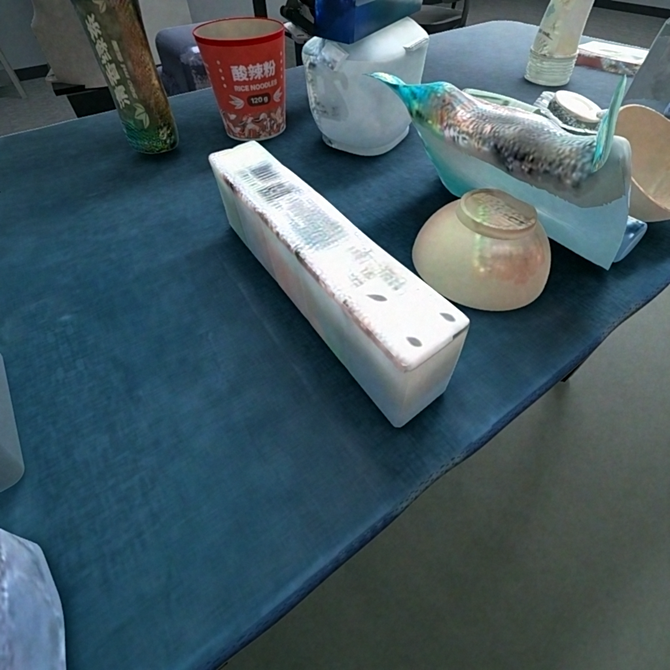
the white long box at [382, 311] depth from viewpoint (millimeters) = 192
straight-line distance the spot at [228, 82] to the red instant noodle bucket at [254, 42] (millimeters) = 54
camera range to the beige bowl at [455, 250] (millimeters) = 283
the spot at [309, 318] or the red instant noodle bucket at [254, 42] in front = spot at [309, 318]
